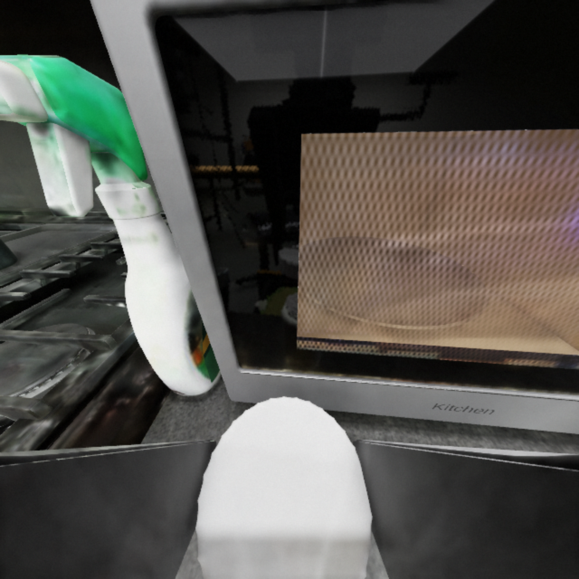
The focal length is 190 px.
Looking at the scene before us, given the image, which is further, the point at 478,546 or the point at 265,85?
the point at 265,85

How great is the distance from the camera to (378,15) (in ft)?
0.198

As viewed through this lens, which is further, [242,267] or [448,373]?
[448,373]

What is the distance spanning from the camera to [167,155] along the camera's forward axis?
84 millimetres

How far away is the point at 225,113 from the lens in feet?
0.252

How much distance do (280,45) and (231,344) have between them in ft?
0.521

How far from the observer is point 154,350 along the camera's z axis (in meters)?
0.173

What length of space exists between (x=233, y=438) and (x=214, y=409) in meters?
0.190

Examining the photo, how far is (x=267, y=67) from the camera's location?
0.225 ft

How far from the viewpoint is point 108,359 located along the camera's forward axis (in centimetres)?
17.9

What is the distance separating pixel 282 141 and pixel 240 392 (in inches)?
8.01

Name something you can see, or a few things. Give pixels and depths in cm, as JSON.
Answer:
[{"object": "stove grate", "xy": [42, 416], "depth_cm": 13.6}]

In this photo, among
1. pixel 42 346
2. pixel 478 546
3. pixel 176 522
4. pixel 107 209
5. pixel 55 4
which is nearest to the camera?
pixel 478 546

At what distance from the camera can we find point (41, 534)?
22 millimetres

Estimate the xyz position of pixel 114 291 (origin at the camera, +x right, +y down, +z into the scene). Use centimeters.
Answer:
(-33.4, 0.4, 37.0)

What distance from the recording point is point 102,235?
1.373ft

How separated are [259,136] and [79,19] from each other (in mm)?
682

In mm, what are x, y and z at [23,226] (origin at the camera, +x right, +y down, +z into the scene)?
(-677, -160, 495)
